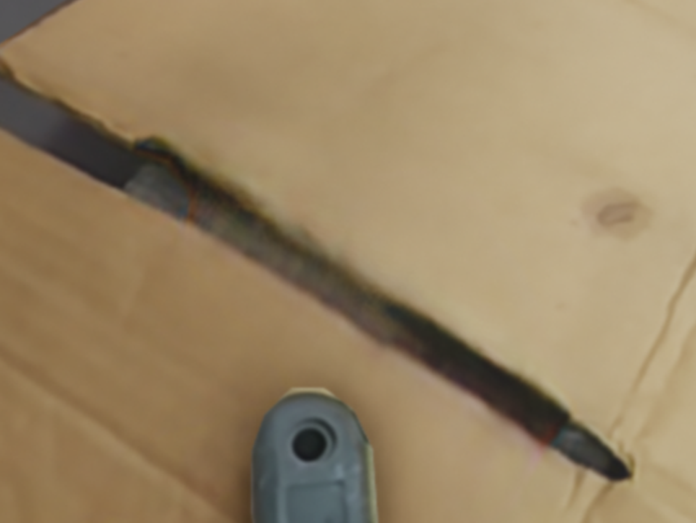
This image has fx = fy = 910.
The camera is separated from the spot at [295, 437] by 0.198 meters.
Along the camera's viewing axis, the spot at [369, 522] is 0.190 meters out.
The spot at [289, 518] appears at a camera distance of 0.189 meters.
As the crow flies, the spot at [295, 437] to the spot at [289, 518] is 0.018 meters.
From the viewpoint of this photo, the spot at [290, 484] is 0.193 meters away.
